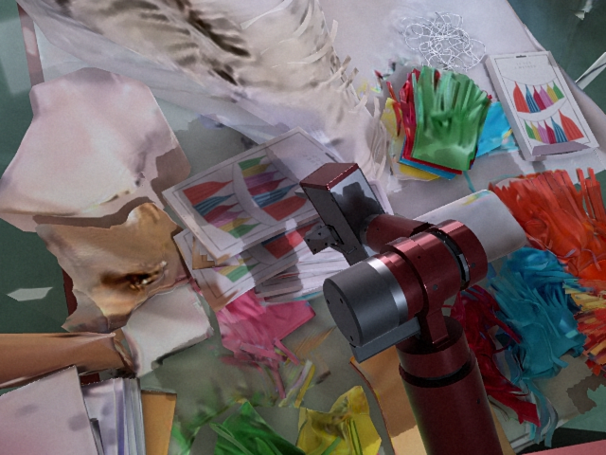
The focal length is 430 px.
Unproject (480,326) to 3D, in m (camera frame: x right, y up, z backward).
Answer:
(0.303, -0.169, -0.735)

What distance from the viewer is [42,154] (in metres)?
0.69

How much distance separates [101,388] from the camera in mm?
623

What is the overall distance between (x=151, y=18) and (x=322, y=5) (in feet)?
1.31

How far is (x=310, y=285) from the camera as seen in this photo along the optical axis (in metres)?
0.71

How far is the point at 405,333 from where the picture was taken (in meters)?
0.34

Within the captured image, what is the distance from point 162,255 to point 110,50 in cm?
42.0

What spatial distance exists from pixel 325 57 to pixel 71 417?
0.75m

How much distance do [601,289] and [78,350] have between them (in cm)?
84.1

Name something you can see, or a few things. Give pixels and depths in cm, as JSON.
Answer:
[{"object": "flat box", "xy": [275, 171], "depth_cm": 67.9}, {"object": "fringed paper sheet", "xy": [463, 115], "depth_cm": 88.5}]

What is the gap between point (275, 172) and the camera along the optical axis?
677 millimetres

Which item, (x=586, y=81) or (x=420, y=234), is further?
(x=586, y=81)

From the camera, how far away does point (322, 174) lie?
1.610ft

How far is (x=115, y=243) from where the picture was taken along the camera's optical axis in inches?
26.25

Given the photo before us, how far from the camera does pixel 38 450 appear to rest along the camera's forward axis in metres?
0.56

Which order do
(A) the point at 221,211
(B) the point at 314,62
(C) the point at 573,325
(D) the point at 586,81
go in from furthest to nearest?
(D) the point at 586,81 → (B) the point at 314,62 → (C) the point at 573,325 → (A) the point at 221,211

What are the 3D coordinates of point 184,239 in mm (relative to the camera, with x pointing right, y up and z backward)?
(-187, -19, -678)

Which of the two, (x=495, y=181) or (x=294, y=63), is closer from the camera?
(x=294, y=63)
